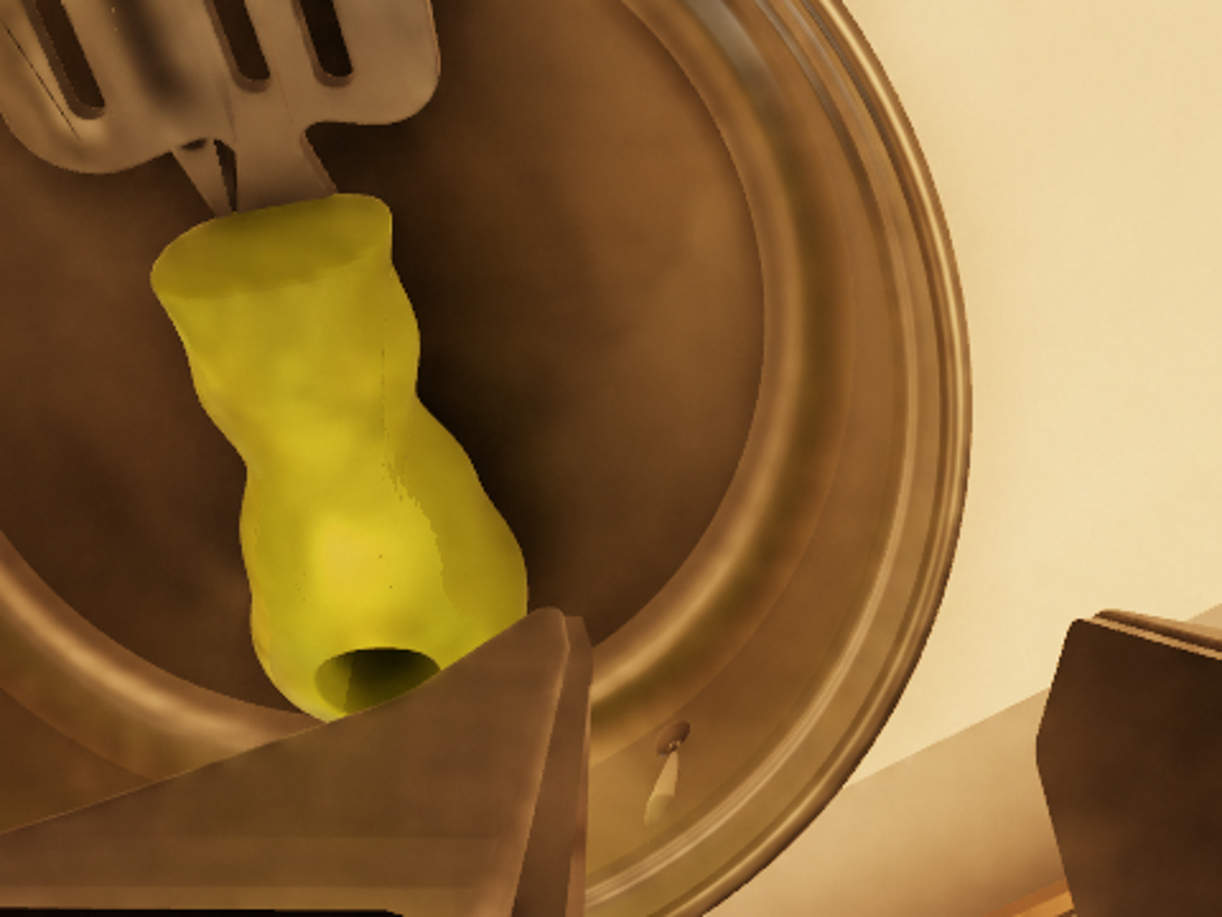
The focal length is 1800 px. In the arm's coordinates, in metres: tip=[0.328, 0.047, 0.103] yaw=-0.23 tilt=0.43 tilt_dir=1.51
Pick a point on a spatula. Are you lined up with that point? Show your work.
Spatula: at (350, 469)
Going straight down, the gripper lands at: (766, 387)
Error right in the picture ≈ -0.033 m
Error up in the picture ≈ 0.000 m
Picture right, in the arm's axes = (cos(yaw), sin(yaw)) = (cos(-0.23), sin(-0.23)) = (0.974, -0.228)
Picture up, in the arm's axes = (-sin(yaw), cos(yaw)) = (0.228, 0.974)
Move = error right × picture right + error up × picture up = -0.033 × (0.974, -0.228) + 0.000 × (0.228, 0.974) = (-0.032, 0.008) m
Target = tip + move = (0.328, 0.047) + (-0.032, 0.008) = (0.296, 0.055) m
Length of the move = √((-0.032)² + 0.008²) = 0.033 m
Lined up (within 0.02 m)? 0.033 ≥ 0.02, so no
